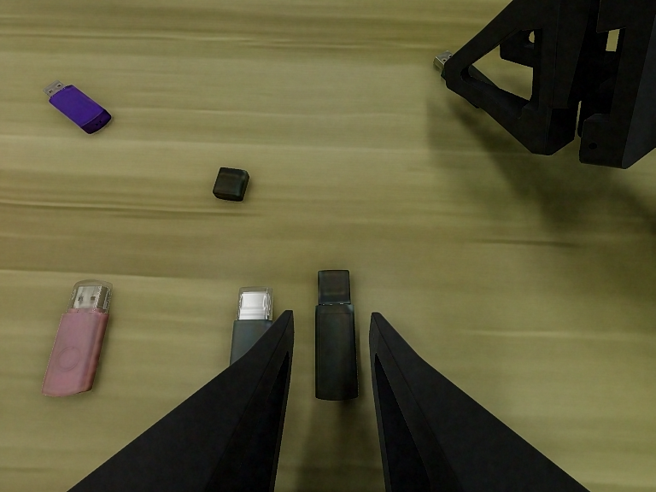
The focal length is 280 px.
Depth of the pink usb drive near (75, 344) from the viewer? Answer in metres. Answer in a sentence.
The camera is 0.133 m from the pink usb drive near (75, 344).
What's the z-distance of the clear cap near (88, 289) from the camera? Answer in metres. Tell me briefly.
0.141 m or so.
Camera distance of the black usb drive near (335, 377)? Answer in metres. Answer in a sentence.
I'd say 0.127 m.
